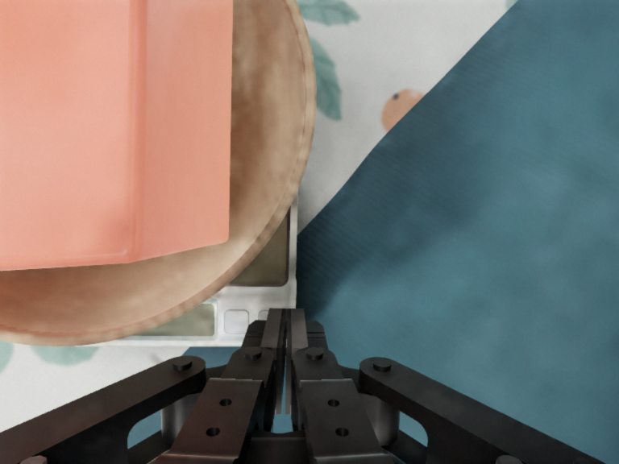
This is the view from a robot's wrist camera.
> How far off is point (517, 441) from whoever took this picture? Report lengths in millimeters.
Roughly 78 mm from the viewpoint.
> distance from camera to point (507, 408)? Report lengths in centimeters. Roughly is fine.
17 cm, roughly.
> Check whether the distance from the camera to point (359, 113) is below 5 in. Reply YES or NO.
NO
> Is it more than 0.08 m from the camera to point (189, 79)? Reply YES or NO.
NO
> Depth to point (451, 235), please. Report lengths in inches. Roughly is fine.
The camera is 7 in from point (451, 235).
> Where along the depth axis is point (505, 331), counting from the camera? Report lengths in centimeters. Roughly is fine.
I'd say 17 cm.
